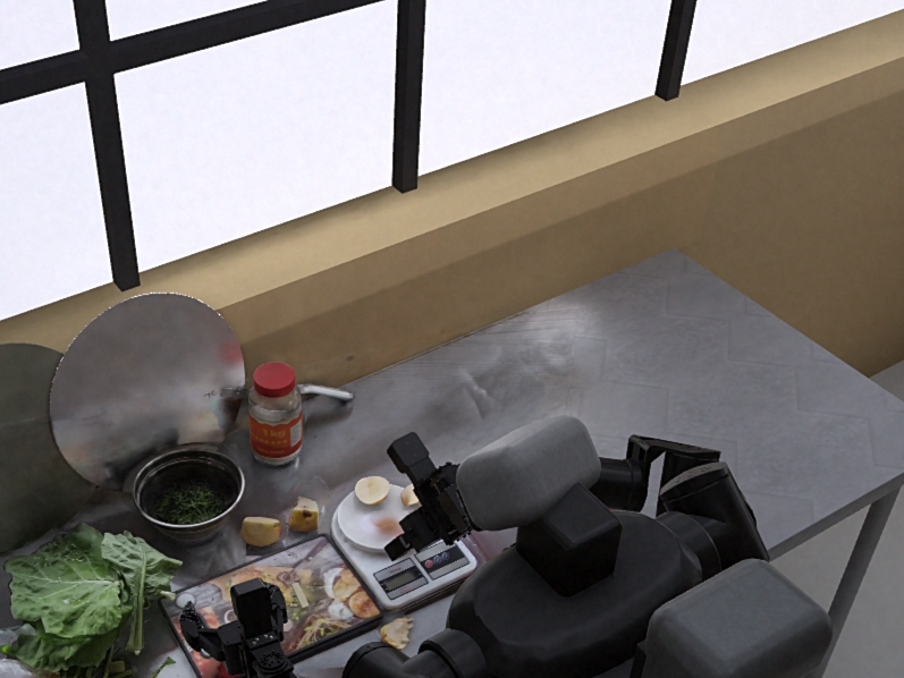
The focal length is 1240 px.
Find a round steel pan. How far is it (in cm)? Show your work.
Location: (148, 379)
Edges: (52, 432), (238, 342)
Span in the image = sqrt((238 - 52)**2 + (432 - 342)**2) = 207 px
Physical span ~ 35.8 cm
Depth = focal length * physical span / span in the image = 1240 * 35.8 / 207 = 214.5 cm
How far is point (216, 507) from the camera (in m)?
2.108
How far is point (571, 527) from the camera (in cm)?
131.4
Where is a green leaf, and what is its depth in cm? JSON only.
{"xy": [145, 566], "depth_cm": 193.7}
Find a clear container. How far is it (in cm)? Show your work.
Location: (278, 414)
Edges: (249, 425), (301, 423)
Span in the image = sqrt((301 - 249)**2 + (425 - 423)**2) = 52 px
Physical span ~ 9.2 cm
Depth = focal length * physical span / span in the image = 1240 * 9.2 / 52 = 219.4 cm
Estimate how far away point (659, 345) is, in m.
2.503
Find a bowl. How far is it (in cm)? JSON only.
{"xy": [166, 465], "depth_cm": 216.2}
